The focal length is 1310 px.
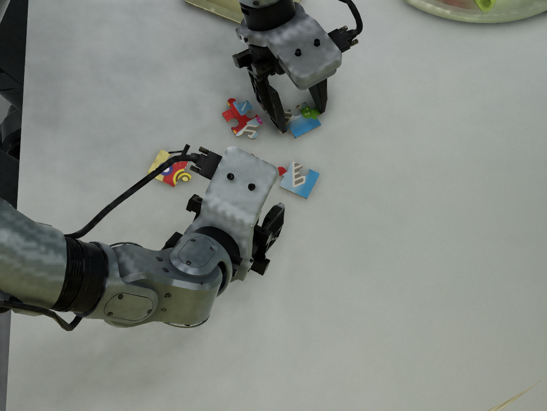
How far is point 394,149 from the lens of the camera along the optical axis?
1292mm

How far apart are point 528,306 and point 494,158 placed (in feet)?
0.509

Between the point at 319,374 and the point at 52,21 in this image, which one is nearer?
the point at 319,374

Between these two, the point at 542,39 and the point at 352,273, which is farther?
the point at 542,39

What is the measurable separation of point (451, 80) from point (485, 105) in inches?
1.70

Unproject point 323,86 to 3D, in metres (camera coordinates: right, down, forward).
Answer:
(0.049, -0.115, 1.273)

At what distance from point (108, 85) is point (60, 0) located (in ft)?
0.364

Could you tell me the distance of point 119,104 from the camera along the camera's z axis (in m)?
1.296

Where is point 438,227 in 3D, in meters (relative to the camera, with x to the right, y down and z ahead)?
(0.158, 0.021, 1.261)

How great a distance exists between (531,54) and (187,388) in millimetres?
494

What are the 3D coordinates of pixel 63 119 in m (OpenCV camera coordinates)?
(-0.206, -0.085, 1.286)

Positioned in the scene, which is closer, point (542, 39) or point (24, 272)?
point (24, 272)

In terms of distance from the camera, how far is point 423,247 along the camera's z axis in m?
1.252

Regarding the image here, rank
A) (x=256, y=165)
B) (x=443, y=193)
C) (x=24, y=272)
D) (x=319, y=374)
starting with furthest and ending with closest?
(x=443, y=193) → (x=319, y=374) → (x=256, y=165) → (x=24, y=272)

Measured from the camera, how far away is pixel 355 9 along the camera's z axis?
121.2 centimetres

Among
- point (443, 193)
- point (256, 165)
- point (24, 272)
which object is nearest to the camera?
point (24, 272)

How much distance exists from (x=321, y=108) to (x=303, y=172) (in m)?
0.068

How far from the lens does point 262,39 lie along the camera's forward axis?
1206mm

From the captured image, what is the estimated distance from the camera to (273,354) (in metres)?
1.202

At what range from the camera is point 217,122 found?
1293 millimetres

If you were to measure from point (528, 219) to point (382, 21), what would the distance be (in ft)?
0.840

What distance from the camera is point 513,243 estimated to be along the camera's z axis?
1.258 meters

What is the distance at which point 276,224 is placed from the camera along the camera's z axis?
1.183 m
